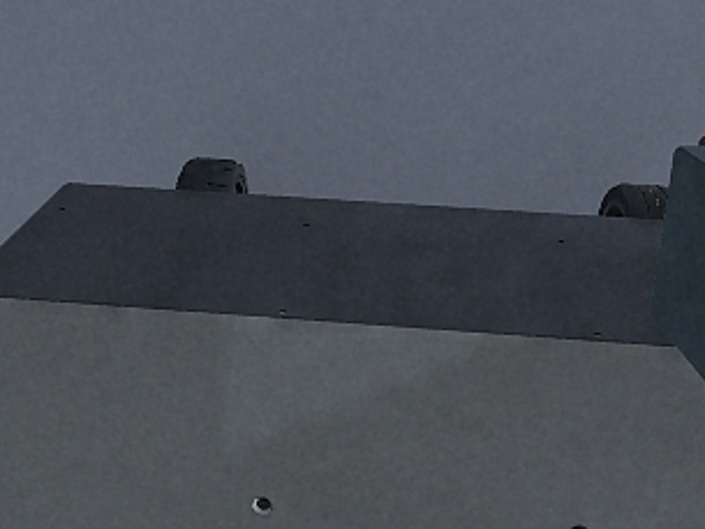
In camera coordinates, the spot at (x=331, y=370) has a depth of 0.522 m.
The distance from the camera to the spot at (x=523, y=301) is 0.542 m.
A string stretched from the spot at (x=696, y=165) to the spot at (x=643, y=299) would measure 0.482 m.
